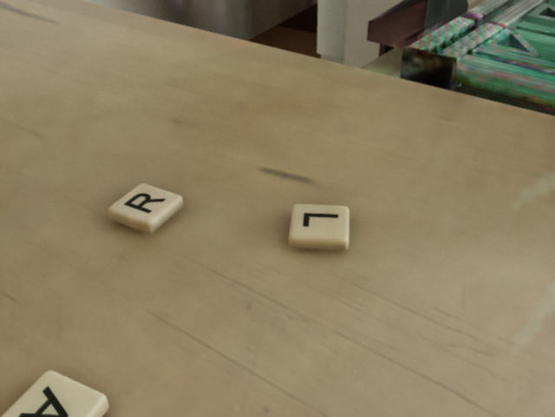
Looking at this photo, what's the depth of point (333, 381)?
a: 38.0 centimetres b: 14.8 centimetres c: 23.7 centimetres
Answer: b
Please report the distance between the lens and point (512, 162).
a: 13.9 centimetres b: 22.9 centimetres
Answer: b
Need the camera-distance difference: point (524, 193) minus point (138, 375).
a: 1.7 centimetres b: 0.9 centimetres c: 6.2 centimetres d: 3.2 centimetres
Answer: c
